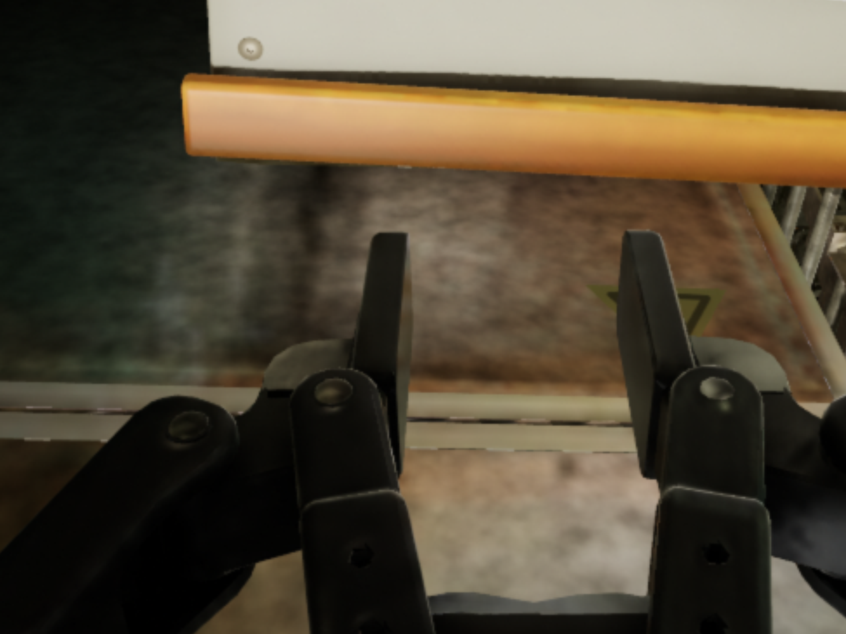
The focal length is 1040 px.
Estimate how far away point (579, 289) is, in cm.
44.4
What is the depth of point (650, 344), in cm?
14.7
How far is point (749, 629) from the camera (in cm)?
9.9
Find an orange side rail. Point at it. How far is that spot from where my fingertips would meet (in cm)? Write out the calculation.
Where the fingertips would meet: at (515, 272), depth: about 18.0 cm
Orange side rail: at (242, 118), depth: about 37.9 cm
Ahead = object depth - fingertip depth = 37.9 - 18.0 = 19.9 cm
Right of the fingertips: about -9.3 cm
Down from the fingertips: about -3.9 cm
Total distance = sqrt(ahead^2 + right^2 + down^2) = sqrt(19.9^2 + (-9.3)^2 + (-3.9)^2) = 22.3 cm
